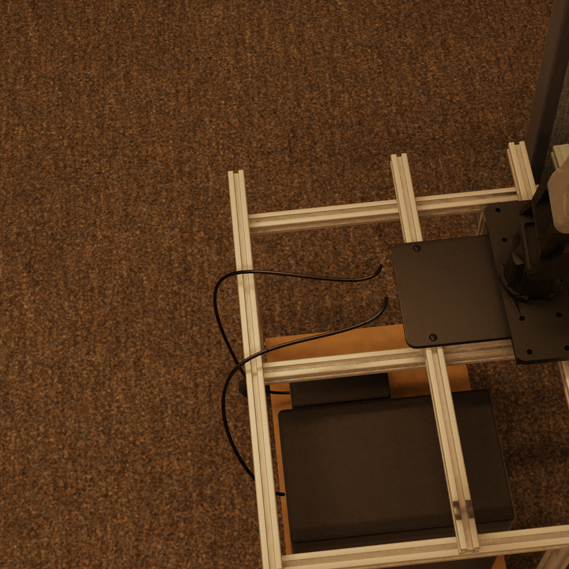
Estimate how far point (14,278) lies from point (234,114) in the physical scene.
About 0.50m.
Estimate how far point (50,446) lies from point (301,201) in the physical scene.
About 0.60m.
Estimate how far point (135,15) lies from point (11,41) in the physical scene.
About 0.24m.
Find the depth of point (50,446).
About 1.75m.
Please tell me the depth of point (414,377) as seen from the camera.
About 1.60m.
